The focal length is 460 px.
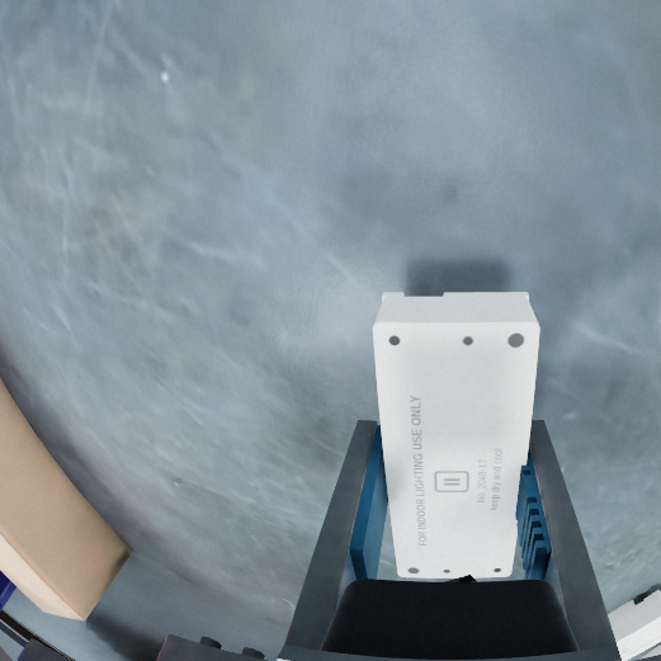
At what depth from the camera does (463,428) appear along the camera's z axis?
4.26 inches

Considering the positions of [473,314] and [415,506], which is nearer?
[473,314]

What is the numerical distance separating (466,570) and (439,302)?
91 millimetres

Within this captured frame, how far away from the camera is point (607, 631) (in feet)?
0.198

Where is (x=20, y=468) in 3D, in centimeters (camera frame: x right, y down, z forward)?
(-20.6, 9.4, 25.0)

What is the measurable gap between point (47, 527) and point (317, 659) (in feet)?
1.001

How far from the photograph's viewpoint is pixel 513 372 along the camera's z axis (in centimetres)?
9.9

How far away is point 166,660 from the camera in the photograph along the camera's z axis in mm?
62

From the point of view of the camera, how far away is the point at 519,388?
0.100 m

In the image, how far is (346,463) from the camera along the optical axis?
0.387 feet

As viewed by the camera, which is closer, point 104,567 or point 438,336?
point 438,336

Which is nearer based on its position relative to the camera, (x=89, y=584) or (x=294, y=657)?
(x=294, y=657)

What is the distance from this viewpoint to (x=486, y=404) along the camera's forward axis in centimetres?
10.4

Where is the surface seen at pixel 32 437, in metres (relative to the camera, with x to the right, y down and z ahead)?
(-0.206, 0.077, 0.267)

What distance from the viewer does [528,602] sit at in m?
0.038

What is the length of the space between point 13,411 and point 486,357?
30.3cm

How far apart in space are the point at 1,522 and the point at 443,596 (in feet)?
0.976
